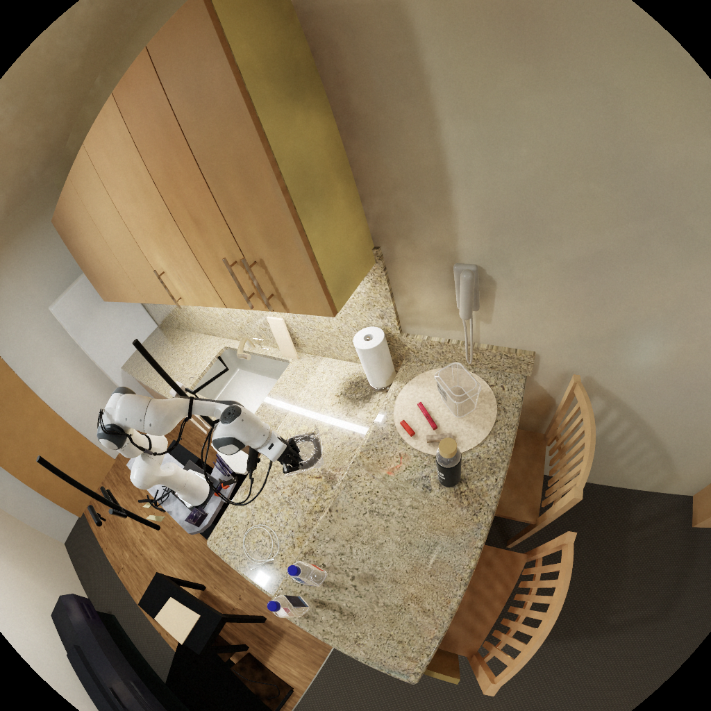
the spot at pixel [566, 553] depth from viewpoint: 0.562 metres.
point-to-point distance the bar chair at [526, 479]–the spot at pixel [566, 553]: 0.551 metres.
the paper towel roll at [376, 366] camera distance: 1.261 metres.
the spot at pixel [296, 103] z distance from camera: 0.563 metres.
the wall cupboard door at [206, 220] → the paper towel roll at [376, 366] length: 0.836 metres.
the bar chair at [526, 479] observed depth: 1.088 metres.
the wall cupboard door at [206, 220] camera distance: 0.780 metres.
